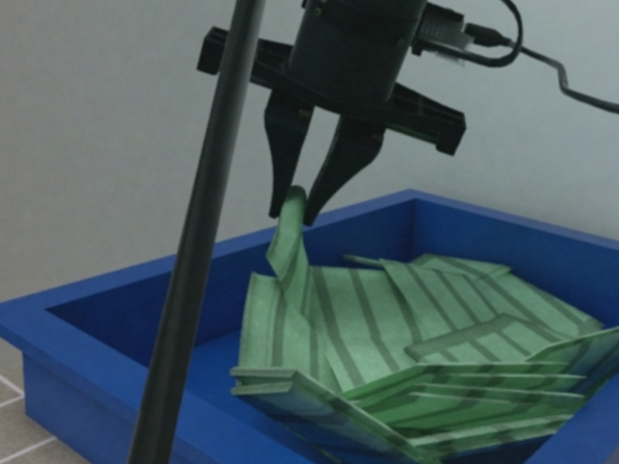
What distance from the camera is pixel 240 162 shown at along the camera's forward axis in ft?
2.76

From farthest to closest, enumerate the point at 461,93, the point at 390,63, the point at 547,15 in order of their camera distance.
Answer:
the point at 461,93 > the point at 547,15 > the point at 390,63

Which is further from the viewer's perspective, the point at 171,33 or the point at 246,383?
the point at 171,33

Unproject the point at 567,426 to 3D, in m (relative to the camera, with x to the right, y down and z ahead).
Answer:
(0.104, 0.078, 0.298)

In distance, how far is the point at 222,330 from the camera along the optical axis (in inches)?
19.27

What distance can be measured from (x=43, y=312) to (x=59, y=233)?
31.24 inches

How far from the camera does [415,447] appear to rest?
0.921ft

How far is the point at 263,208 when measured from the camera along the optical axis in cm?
83.0

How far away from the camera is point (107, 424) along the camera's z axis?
0.35 meters

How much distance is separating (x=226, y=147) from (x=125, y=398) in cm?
24.1

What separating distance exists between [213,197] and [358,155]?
0.30m

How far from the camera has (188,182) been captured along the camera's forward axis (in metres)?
0.91

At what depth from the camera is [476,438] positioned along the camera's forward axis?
0.964ft

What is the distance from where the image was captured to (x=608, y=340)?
0.34 metres

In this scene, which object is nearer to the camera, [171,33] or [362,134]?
[362,134]

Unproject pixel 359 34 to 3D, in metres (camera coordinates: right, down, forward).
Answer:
(0.024, -0.094, 0.350)

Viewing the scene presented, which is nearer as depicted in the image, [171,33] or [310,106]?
[310,106]

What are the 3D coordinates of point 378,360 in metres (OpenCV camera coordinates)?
(0.039, 0.072, 0.422)

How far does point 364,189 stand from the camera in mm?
725

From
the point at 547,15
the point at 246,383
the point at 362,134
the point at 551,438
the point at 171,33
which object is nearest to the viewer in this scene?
the point at 551,438

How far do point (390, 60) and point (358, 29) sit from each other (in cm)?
2.5

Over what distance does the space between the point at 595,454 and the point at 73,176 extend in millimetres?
935

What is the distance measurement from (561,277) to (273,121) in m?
0.28
